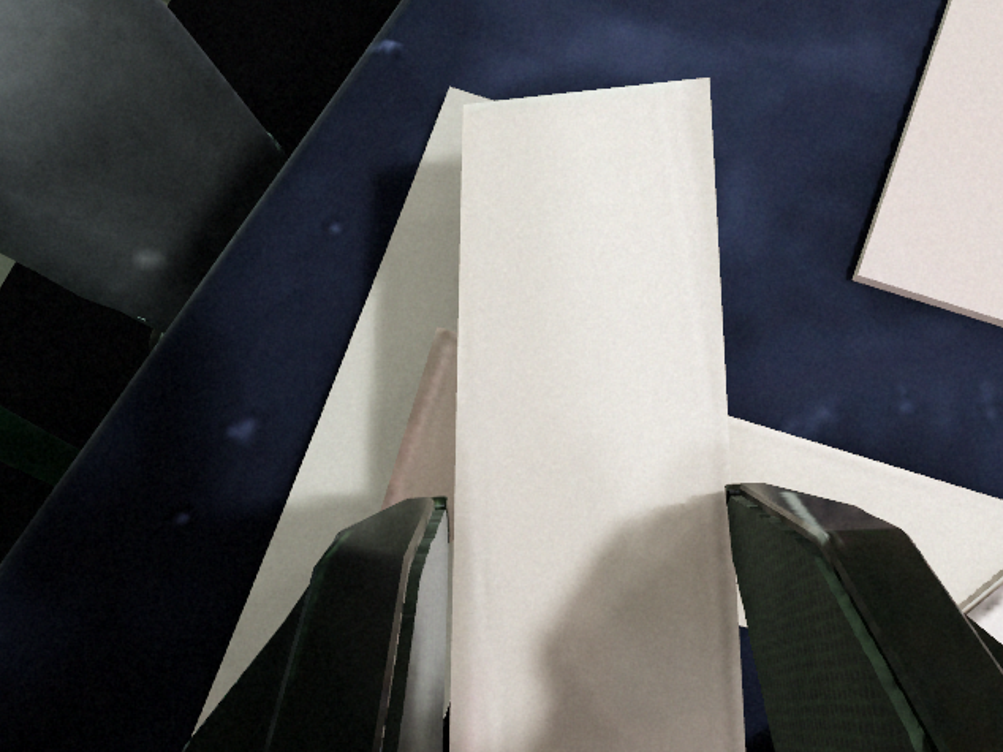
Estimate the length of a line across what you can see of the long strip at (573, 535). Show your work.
Real size ≈ 3.1 cm
Edge pixels: (454, 535), (729, 535)
Size in the image = 729 - 454 = 275 px
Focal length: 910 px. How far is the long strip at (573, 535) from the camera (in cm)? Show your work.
Distance from the camera = focal length · real size / size in the image = 910 · 3.1 / 275 = 10.3 cm
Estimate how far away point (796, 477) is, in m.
0.13
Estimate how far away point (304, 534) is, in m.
0.13
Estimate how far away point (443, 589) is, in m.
0.10
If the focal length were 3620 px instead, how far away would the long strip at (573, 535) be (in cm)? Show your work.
Distance from the camera = focal length · real size / size in the image = 3620 · 3.1 / 275 = 40.8 cm
